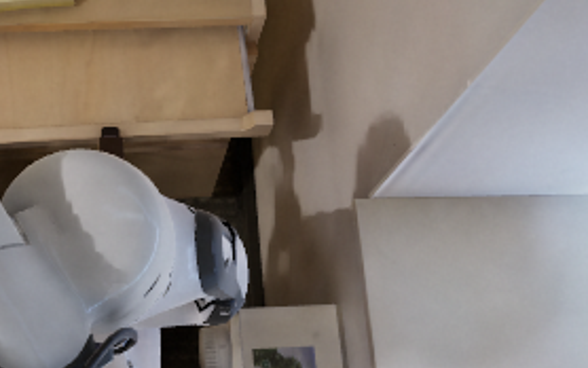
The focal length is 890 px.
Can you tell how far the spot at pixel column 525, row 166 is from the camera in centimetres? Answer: 95 centimetres.
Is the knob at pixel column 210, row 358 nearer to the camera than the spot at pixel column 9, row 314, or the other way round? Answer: The spot at pixel column 9, row 314.
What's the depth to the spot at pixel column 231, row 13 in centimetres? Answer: 110 centimetres.
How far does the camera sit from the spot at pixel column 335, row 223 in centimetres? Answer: 115 centimetres.
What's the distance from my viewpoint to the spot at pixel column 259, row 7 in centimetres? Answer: 110 centimetres.
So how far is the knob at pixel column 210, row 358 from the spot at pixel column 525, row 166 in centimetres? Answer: 44 centimetres.
